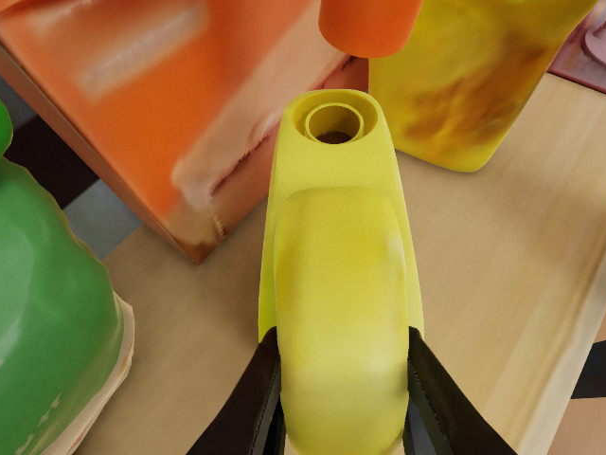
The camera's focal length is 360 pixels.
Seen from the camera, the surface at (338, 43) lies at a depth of 119 mm.
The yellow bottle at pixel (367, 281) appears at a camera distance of 88 mm.
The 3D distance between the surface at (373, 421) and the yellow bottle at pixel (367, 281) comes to 32 mm.
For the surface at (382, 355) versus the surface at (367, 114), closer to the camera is the surface at (382, 355).
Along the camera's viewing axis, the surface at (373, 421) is 81 mm out.
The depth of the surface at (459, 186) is 364 mm.
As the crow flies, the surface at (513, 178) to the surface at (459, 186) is 57 mm.
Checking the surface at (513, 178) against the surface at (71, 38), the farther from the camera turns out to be the surface at (513, 178).
